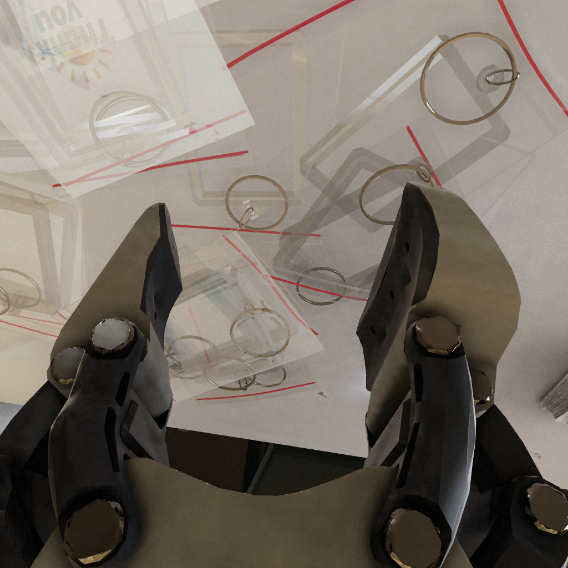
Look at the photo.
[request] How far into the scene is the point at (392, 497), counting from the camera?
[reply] I'd estimate 6.4 cm.
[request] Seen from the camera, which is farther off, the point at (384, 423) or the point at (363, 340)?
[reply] It would be the point at (363, 340).
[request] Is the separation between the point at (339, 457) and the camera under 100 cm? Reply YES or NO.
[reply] YES.
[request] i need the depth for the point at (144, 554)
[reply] Roughly 6.2 cm.
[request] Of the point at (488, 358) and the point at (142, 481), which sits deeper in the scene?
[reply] The point at (488, 358), by depth.
